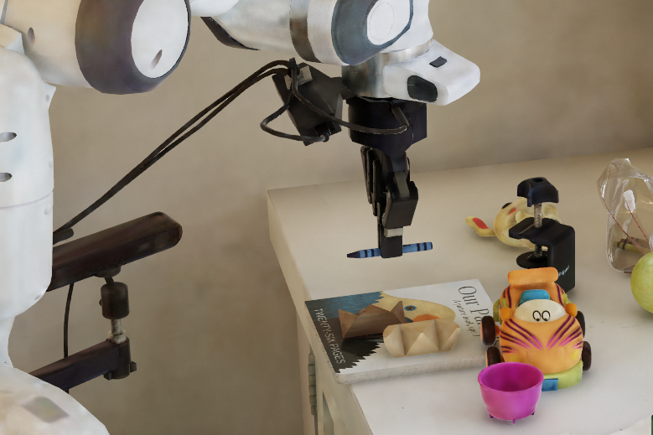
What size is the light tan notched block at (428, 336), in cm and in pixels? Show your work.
Physical size ≈ 7.2 cm
Opposite edges: (384, 342), (459, 332)
Size in pixels = √((459 − 384)² + (342 − 332)²) = 76 px
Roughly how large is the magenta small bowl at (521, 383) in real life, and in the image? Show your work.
Physical size ≈ 5.6 cm
Opposite edges: (479, 385), (539, 397)
Size in pixels = √((539 − 479)² + (397 − 385)²) = 61 px
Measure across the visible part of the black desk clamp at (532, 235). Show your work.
Physical size ≈ 6.7 cm
Opposite edges: (509, 235), (574, 235)
Size in pixels = 574 − 509 = 65 px
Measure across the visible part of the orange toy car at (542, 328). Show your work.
Physical size ≈ 10.1 cm
Opposite edges: (481, 341), (585, 320)
Size in pixels = √((585 − 481)² + (341 − 320)²) = 106 px
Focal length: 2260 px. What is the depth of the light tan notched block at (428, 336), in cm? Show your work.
Distance from the camera = focal length × physical size ÷ size in pixels = 2260 × 7.2 ÷ 76 = 214.1 cm
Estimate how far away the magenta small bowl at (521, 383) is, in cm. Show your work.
Distance from the camera = focal length × physical size ÷ size in pixels = 2260 × 5.6 ÷ 61 = 207.5 cm
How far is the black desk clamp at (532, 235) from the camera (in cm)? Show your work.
Distance from the camera = focal length × physical size ÷ size in pixels = 2260 × 6.7 ÷ 65 = 233.0 cm
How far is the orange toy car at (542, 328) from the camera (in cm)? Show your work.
Distance from the camera = focal length × physical size ÷ size in pixels = 2260 × 10.1 ÷ 106 = 215.3 cm
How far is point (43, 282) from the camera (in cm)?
167.0
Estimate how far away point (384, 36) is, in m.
2.02
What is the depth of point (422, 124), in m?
2.15
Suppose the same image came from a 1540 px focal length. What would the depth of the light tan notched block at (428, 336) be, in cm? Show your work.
Distance from the camera = focal length × physical size ÷ size in pixels = 1540 × 7.2 ÷ 76 = 145.9 cm
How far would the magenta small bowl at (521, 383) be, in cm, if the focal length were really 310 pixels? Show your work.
Distance from the camera = focal length × physical size ÷ size in pixels = 310 × 5.6 ÷ 61 = 28.5 cm
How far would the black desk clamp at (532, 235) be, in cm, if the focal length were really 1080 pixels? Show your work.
Distance from the camera = focal length × physical size ÷ size in pixels = 1080 × 6.7 ÷ 65 = 111.3 cm
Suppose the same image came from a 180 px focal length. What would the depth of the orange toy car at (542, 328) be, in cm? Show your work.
Distance from the camera = focal length × physical size ÷ size in pixels = 180 × 10.1 ÷ 106 = 17.2 cm
